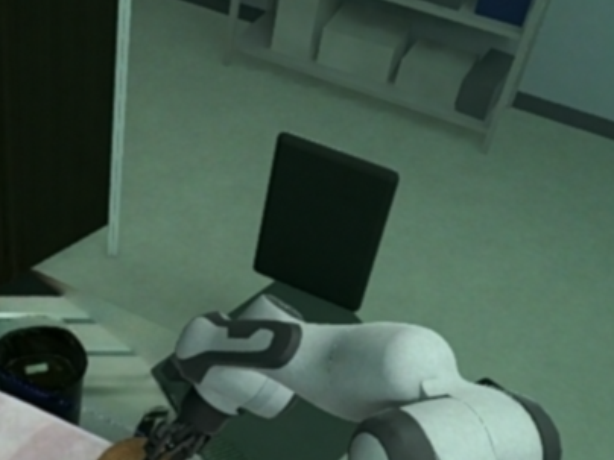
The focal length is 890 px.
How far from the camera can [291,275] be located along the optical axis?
2286 mm

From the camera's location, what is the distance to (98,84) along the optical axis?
8.118 feet

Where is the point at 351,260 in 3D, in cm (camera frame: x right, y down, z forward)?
(10.6, 7.4, 218.6)

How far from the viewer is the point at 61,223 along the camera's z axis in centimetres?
265.7

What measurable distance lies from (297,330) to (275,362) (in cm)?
4.4

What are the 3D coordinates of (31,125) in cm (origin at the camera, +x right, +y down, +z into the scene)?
(-74.2, -28.4, 235.2)

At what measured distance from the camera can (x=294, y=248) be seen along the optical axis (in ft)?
7.33

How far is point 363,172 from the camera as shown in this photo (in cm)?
204.1

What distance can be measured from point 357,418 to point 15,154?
1670 mm

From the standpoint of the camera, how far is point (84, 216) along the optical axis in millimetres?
2726

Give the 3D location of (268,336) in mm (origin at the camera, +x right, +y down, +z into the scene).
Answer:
(-46, 125, 1049)

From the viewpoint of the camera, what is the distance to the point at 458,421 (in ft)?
2.78

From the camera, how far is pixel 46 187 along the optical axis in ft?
8.28

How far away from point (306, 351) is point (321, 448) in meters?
0.96

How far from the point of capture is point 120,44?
2.45 metres
